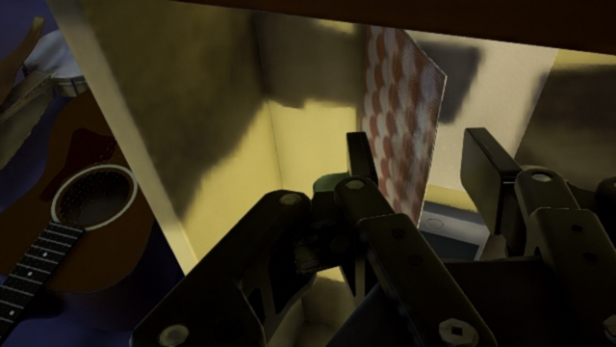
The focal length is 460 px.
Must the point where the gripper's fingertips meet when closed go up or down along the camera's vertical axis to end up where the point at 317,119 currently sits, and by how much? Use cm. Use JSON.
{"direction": "up", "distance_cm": 2.0}

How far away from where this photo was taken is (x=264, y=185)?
24.6cm

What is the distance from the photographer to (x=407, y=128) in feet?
0.55

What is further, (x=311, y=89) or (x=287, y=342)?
(x=287, y=342)

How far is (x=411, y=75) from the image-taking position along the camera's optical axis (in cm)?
15.0

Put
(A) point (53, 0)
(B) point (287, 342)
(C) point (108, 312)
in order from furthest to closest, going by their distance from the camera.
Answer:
(C) point (108, 312)
(B) point (287, 342)
(A) point (53, 0)

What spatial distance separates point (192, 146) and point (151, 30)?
48 mm

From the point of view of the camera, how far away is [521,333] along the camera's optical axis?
0.08 metres

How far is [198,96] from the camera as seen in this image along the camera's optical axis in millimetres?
168

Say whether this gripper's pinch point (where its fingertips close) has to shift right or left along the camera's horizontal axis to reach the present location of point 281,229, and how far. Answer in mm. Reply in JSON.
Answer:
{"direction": "left", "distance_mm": 45}

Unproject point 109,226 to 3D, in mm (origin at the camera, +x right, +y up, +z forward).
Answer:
(-283, -75, 656)

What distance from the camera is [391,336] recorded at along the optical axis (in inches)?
3.15

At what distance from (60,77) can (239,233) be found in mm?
1066

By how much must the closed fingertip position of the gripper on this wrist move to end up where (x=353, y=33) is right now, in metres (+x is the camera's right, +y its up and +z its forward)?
(-0.021, 0.049, 0.013)

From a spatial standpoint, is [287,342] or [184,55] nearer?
[184,55]

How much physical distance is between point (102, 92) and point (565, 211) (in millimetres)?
124

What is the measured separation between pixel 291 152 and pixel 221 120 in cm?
6.6

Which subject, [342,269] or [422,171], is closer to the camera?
[342,269]

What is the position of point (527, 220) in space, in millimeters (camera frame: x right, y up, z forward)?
(51, -11, 108)

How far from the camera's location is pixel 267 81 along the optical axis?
0.22 meters

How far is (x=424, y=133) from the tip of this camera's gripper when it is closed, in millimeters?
17

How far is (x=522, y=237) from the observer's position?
12.6 cm

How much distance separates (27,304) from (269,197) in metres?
0.59

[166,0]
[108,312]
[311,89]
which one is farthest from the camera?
[108,312]

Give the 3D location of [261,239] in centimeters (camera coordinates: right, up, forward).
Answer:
(-1.1, -1.5, 10.4)

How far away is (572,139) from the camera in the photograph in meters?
0.18

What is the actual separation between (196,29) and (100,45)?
1.74 inches
